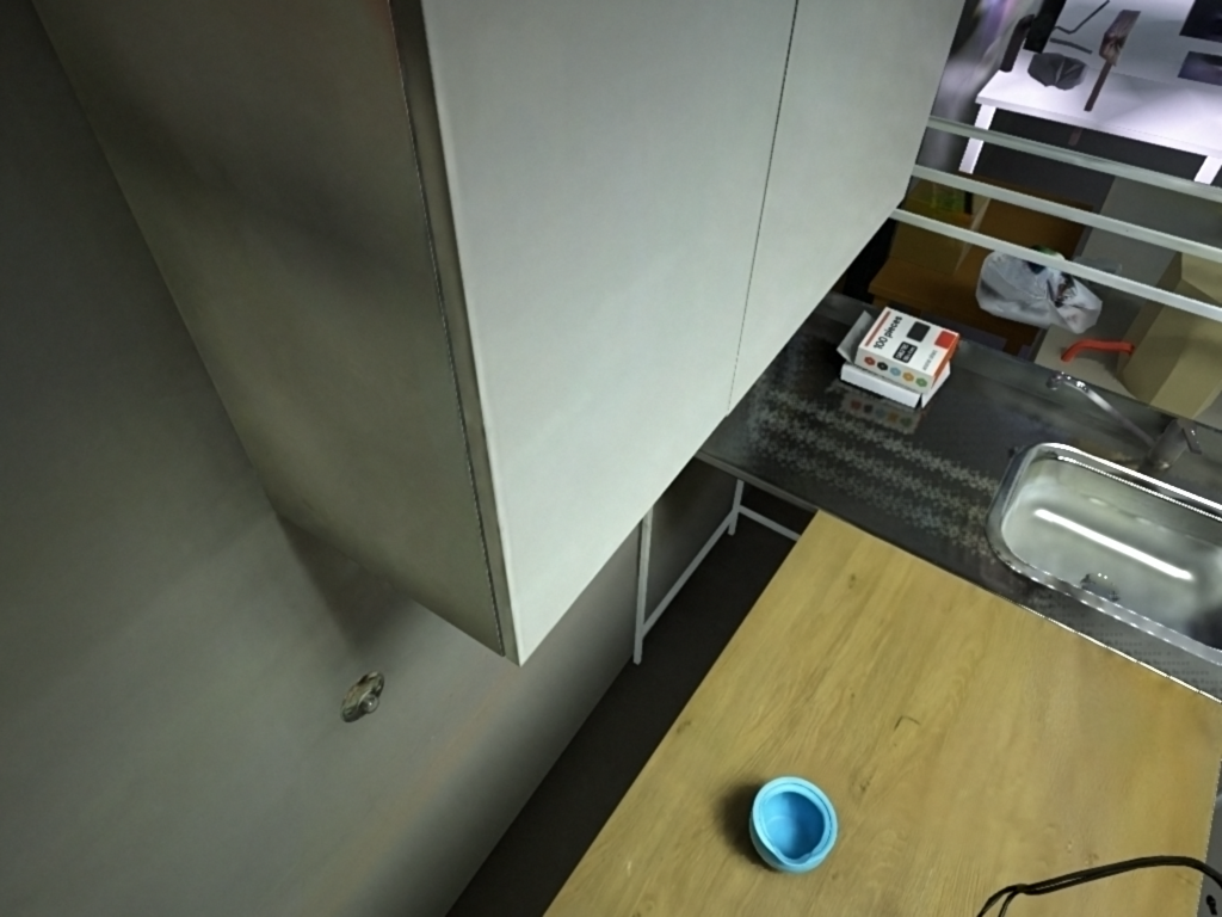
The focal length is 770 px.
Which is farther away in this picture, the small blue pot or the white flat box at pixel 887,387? The white flat box is the farther one.
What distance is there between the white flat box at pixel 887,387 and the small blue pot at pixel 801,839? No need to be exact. Straight line: 3 feet.
